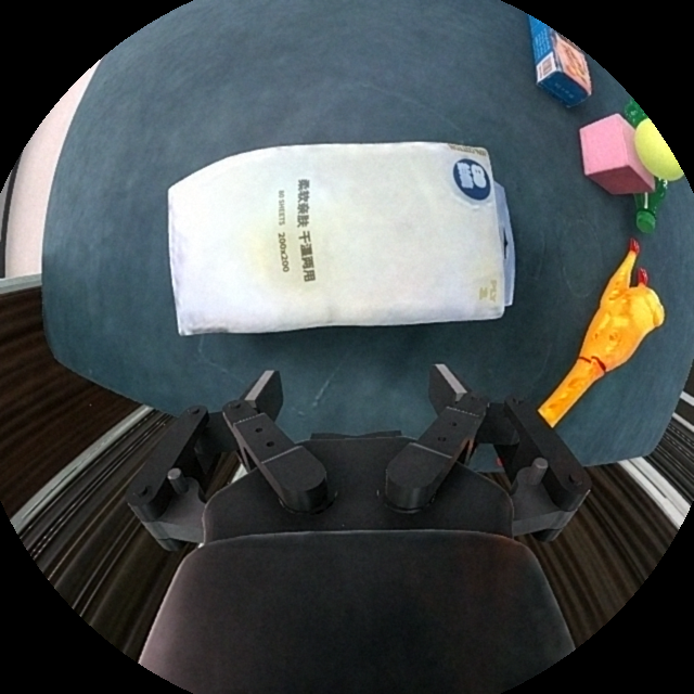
What offset, measured in the gripper's frame, separates the fingertips from the white rectangular pack @ (269, 270)? I need it in centimetres.
Answer: left by 4.9 / up by 6.3 / forward by 0.6
To point the jaws dead-on at the yellow rubber chicken @ (622, 323), how much should they move horizontally and vertically in the tool frame? I need it in centimetres.
Answer: right by 27.9 / up by 3.8
Is the spot at pixel (377, 151) inside 6 centimeters of the manipulator's finger tips? Return a boolean.
Answer: false
left/right + up/down from the gripper's centerline to the spot at pixel (306, 315)
I need it in centimetres.
Answer: left by 2.8 / up by 3.7
If the gripper were to line up with the spot at pixel (222, 304), would it shift left or right?
Answer: left
